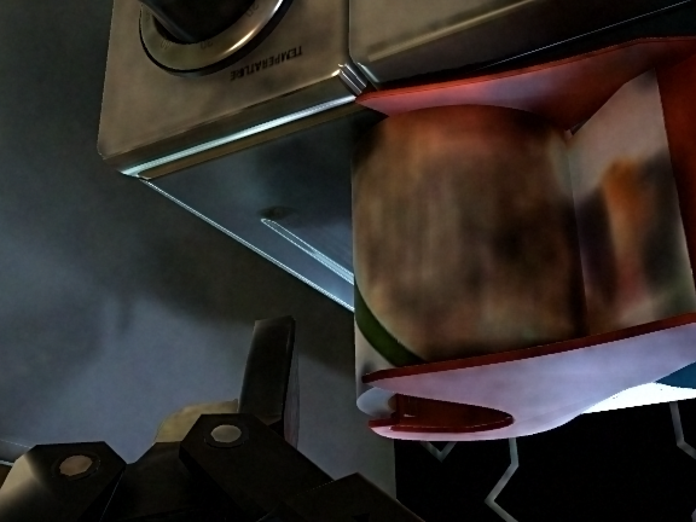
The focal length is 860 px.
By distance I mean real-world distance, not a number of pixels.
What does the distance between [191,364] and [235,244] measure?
71 mm

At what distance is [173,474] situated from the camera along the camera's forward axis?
116 mm

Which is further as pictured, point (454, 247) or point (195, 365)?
point (195, 365)

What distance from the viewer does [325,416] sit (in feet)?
1.48

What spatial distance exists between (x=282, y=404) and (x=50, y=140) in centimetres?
20.1

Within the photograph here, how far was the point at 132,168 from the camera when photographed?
202mm

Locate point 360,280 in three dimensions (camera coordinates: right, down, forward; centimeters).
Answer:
(0.3, 0.4, 17.3)

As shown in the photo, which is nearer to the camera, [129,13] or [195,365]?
[129,13]

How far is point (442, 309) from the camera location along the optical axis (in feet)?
0.51

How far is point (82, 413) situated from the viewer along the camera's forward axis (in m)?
0.28

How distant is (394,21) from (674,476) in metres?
0.45

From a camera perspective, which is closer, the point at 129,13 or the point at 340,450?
the point at 129,13

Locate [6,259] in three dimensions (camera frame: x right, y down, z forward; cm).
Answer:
(-10.5, -0.1, 26.5)

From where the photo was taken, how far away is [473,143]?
16.6 cm

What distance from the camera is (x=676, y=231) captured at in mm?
139

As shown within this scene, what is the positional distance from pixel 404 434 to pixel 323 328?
28.3cm

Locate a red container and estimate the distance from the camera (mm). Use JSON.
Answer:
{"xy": [599, 285], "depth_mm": 159}

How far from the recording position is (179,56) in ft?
0.63
